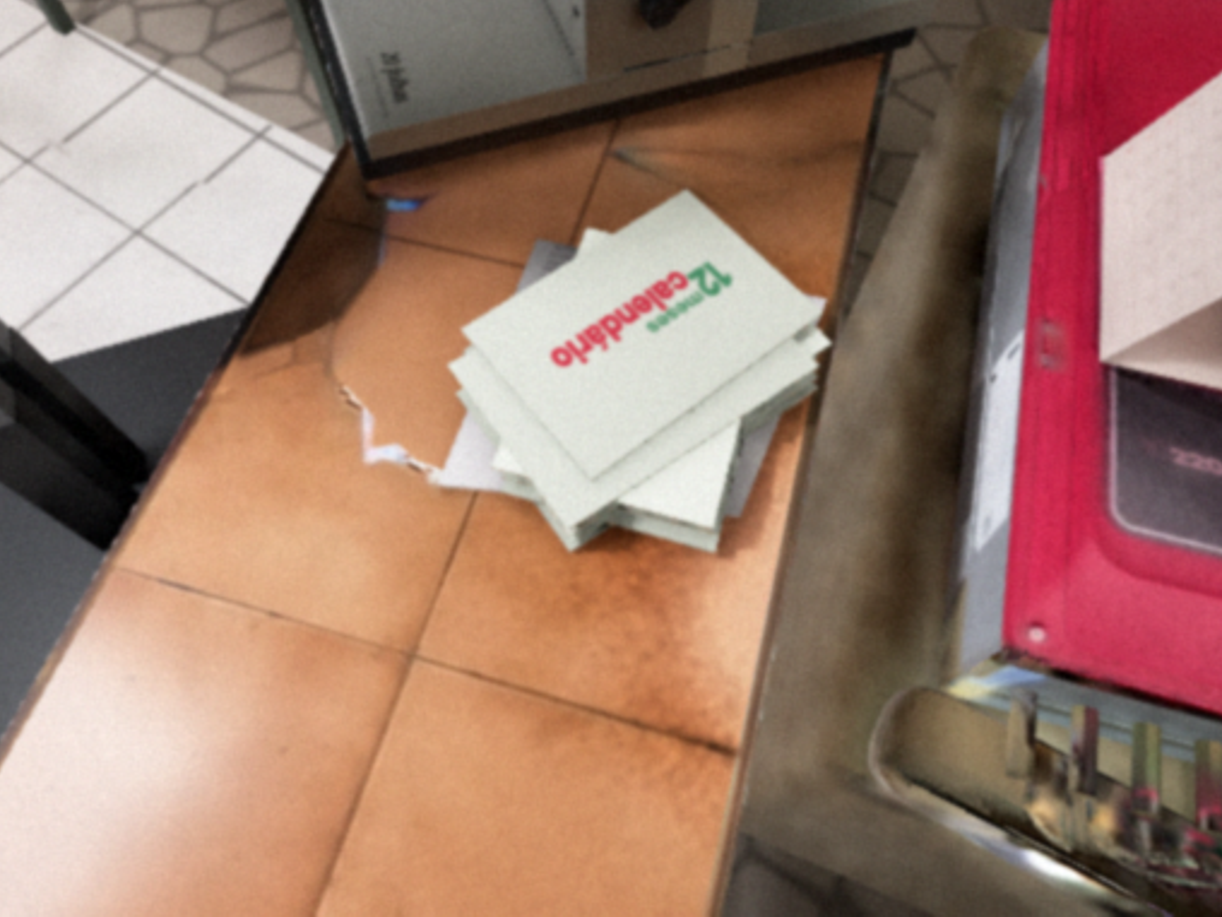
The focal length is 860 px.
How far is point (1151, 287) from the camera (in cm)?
56.4
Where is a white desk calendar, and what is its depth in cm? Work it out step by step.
Location: (1208, 157)
Endpoints: (1206, 384), (1213, 79)
Apparent size = √((1213 - 1206)² + (384 - 79)²) = 305 px
Actual size ≈ 21.0 cm
Distance from the camera = focal length × actual size / apparent size = 860 × 21.0 / 305 = 59.2 cm
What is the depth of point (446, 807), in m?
0.473
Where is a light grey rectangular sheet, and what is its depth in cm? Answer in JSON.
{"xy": [463, 463], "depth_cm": 56.4}
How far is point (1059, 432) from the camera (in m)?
0.568
